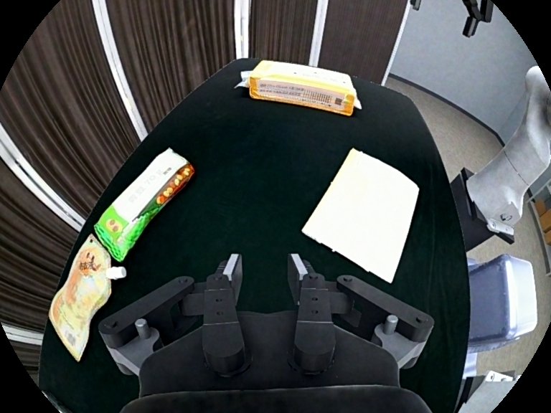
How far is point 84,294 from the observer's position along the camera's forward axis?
185 millimetres

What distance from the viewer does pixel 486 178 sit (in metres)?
0.29

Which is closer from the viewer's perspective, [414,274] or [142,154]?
[414,274]

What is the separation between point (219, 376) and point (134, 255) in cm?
28.1

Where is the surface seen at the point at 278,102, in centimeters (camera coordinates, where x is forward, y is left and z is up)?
(46.7, -0.8, 25.7)

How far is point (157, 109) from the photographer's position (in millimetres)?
781

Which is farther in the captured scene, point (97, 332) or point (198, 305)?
point (97, 332)

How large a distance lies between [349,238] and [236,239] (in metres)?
0.16

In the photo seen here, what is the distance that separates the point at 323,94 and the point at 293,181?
10.09 inches

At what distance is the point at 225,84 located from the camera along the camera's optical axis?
51.9cm

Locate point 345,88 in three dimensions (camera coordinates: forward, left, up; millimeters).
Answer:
(416, -167, 282)

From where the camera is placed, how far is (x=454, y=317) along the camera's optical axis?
209 millimetres

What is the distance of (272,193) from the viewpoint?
317mm

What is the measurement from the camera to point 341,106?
43.8 centimetres

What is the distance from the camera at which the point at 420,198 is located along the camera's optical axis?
0.33m

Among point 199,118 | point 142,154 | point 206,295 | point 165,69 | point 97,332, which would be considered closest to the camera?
point 206,295

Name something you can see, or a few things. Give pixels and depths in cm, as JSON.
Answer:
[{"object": "folded white paper", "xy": [374, 196], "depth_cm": 31.7}, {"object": "beige spout pouch", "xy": [95, 269], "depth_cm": 20.8}, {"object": "yellow tissue pack", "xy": [331, 91], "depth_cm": 41.7}]

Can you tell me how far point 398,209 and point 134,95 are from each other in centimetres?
104.5
